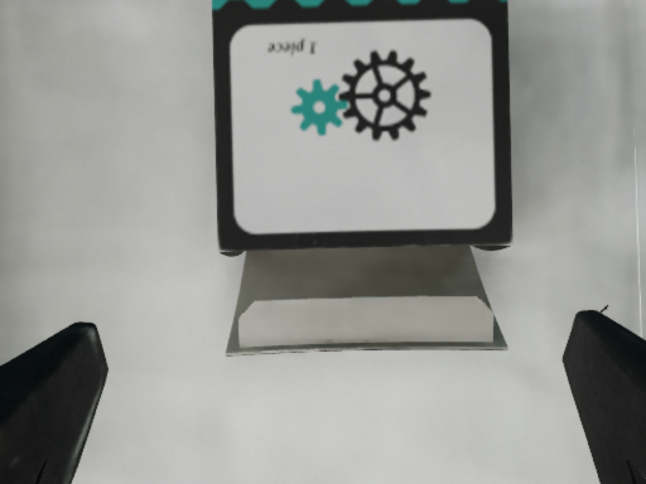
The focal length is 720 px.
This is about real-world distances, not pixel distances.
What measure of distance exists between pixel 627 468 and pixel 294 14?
9.9 centimetres

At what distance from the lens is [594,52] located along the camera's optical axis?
18.8 cm

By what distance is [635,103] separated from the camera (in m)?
0.186

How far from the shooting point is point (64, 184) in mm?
190

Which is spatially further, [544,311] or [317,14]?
[544,311]

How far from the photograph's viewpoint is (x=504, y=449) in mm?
189

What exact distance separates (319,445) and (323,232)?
73 mm

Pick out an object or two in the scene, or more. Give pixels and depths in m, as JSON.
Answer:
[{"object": "black box", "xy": [321, 121], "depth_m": 0.142}]

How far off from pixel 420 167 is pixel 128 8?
97mm

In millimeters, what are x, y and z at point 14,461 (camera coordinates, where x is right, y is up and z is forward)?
(-36, -25, 83)

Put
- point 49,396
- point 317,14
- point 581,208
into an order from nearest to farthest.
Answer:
point 49,396 < point 317,14 < point 581,208

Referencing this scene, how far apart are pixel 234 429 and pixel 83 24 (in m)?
0.113

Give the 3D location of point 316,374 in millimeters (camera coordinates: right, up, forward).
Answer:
(-2, -35, 190)

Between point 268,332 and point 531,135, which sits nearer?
point 268,332

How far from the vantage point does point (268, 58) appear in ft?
0.465

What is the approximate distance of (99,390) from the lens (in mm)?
109

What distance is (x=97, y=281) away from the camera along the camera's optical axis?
19.0 cm

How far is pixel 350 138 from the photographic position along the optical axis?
0.142 m
